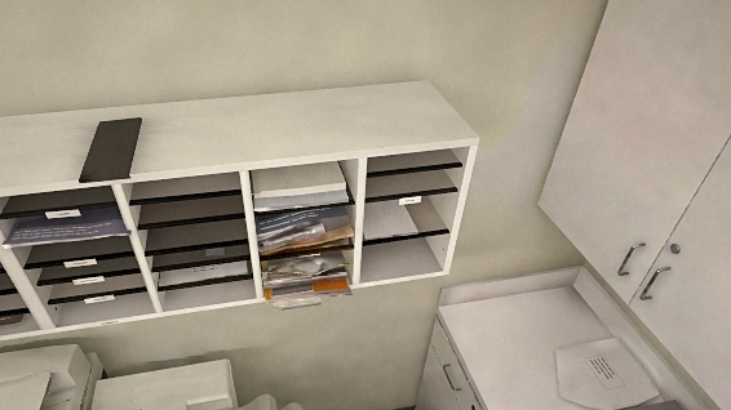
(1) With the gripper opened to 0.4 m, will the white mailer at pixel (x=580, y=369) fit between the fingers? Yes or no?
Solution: yes
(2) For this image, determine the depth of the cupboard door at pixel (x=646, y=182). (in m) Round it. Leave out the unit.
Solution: 1.1
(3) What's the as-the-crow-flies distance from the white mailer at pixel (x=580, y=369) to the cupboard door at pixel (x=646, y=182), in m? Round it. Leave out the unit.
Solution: 0.8
